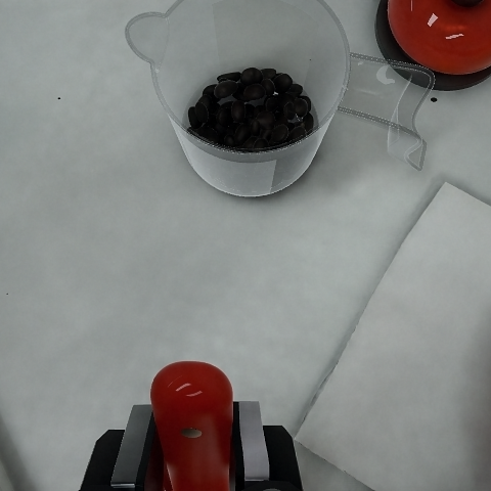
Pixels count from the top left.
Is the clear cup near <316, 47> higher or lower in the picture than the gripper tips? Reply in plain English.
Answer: The clear cup near <316, 47> is higher in the picture.
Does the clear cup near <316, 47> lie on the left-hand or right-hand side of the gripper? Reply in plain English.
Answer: That's right.
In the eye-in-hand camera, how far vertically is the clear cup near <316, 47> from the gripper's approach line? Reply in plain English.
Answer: 8.7 centimeters up in the tool frame.
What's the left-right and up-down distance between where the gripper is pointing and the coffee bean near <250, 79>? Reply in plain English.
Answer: Roughly 1.8 centimeters right and 7.2 centimeters up.
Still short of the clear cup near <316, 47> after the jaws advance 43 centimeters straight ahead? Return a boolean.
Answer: false
